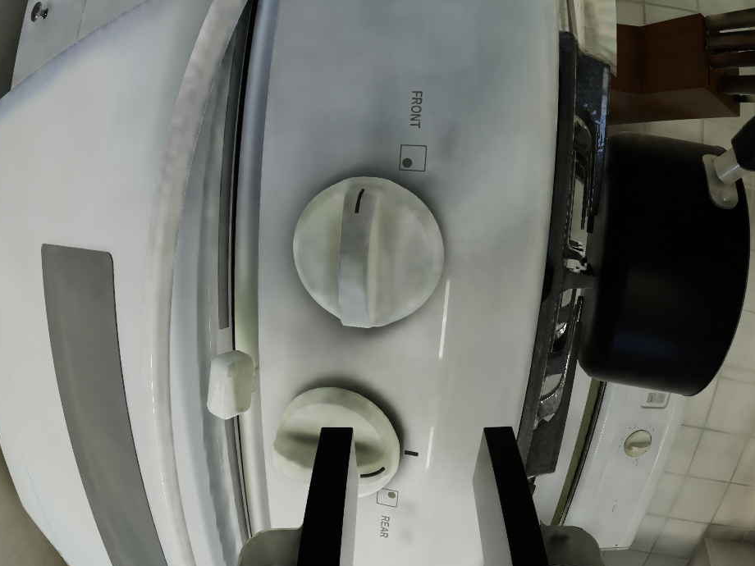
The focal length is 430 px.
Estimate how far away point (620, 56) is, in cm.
45.6
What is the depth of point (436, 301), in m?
0.164
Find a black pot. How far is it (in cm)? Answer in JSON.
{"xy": [655, 269], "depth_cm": 19.7}
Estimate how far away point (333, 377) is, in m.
0.182
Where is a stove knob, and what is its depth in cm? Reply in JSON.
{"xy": [363, 266], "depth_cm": 13.7}
